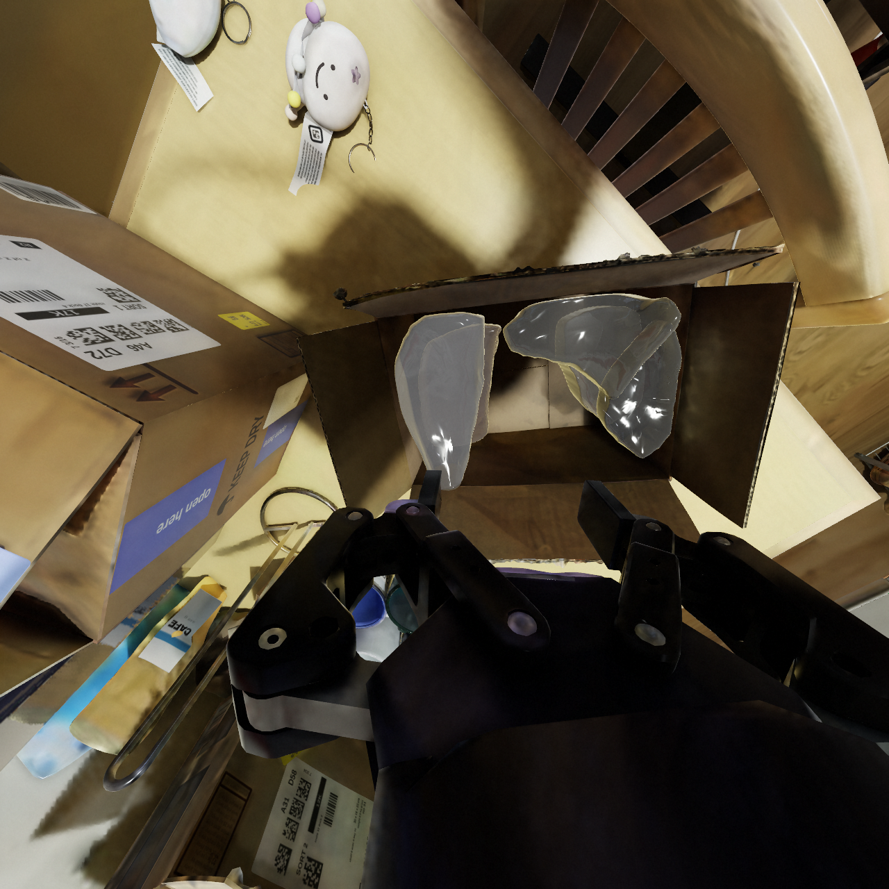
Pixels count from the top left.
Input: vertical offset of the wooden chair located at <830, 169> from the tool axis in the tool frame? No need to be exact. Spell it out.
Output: eighteen centimetres up
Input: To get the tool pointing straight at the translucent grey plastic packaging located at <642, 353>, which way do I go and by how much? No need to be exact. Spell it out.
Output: eleven centimetres right, six centimetres up
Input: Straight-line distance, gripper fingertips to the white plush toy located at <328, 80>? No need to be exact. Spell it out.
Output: thirty-six centimetres
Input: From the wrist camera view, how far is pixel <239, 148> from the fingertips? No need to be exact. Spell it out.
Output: forty-four centimetres
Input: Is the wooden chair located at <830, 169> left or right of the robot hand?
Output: right
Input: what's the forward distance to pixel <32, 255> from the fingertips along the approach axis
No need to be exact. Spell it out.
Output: eleven centimetres
